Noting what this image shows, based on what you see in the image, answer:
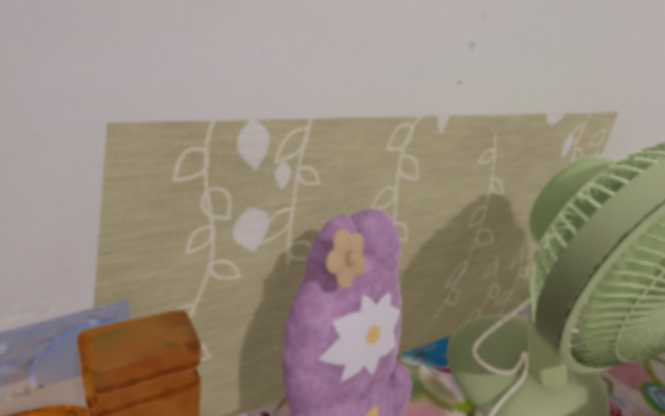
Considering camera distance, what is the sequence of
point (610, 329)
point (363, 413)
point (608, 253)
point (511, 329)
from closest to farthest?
1. point (608, 253)
2. point (610, 329)
3. point (363, 413)
4. point (511, 329)

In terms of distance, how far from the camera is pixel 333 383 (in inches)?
14.88

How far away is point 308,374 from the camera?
37.1 cm

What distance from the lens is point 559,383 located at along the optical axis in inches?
20.04

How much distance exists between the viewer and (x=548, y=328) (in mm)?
369

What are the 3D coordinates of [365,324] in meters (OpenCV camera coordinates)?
(0.027, 0.090, 0.378)

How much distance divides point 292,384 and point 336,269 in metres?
0.10

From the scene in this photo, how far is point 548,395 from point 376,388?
0.705 ft

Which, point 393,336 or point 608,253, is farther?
point 393,336

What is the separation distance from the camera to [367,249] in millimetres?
397

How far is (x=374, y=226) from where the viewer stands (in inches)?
15.74

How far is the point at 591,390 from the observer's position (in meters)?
0.52

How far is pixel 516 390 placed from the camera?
50.8cm

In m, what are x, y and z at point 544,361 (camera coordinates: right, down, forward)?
(0.228, 0.163, 0.506)

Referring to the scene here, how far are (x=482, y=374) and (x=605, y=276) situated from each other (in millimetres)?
237

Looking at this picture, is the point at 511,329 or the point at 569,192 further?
the point at 511,329
